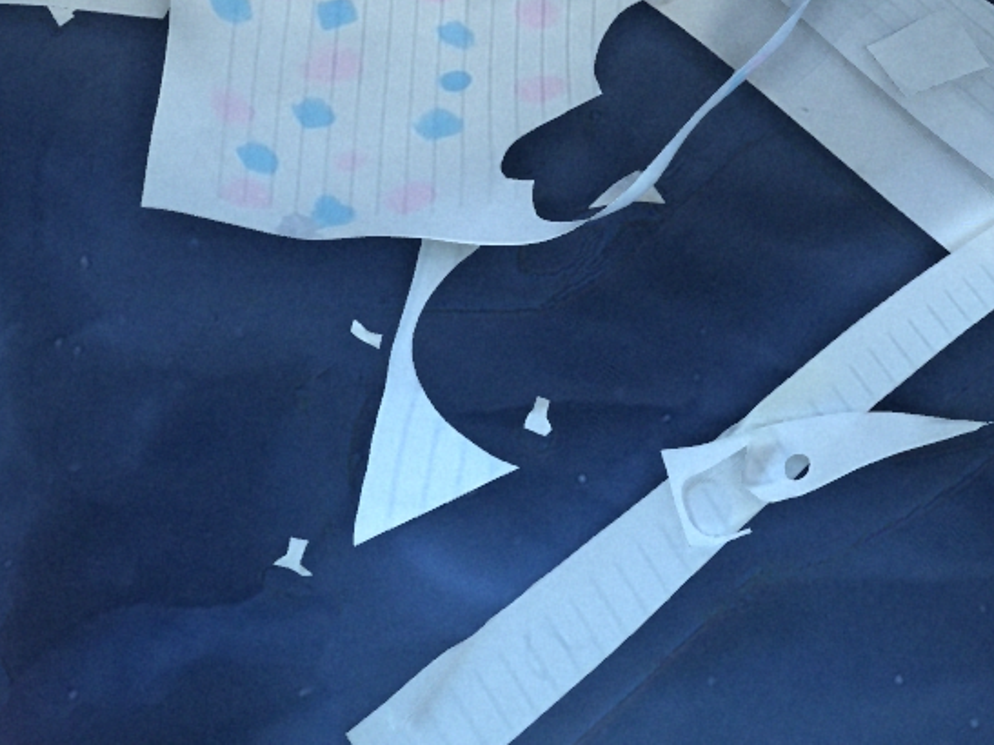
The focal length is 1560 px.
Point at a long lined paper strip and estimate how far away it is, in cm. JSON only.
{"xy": [607, 578], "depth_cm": 41.4}
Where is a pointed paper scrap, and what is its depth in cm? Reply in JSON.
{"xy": [845, 446], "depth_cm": 42.3}
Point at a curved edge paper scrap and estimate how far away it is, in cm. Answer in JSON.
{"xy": [415, 451], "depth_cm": 42.3}
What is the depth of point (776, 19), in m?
0.475
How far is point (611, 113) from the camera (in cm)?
46.5
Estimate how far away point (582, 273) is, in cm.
44.7
